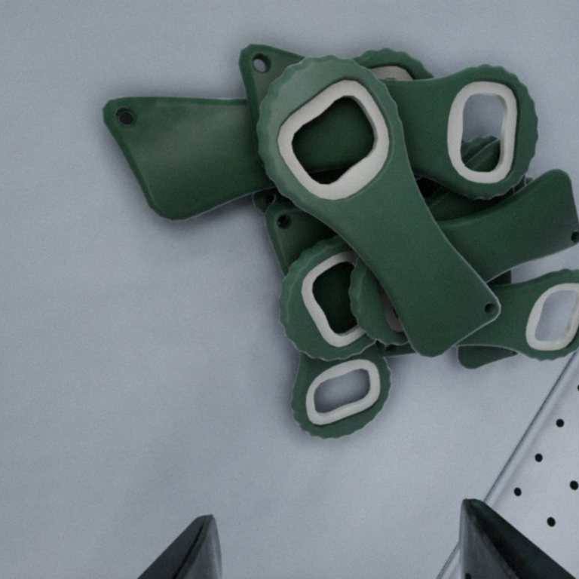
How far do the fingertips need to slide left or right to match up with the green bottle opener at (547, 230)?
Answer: right by 3.5 inches
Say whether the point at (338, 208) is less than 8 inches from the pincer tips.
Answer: yes
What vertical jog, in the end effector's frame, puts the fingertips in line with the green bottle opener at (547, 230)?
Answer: up by 1.5 inches
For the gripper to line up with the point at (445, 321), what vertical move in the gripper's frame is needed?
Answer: up by 0.5 inches
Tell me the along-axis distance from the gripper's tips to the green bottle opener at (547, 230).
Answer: 4.3 inches
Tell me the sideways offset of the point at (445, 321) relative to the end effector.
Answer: right by 1.6 inches
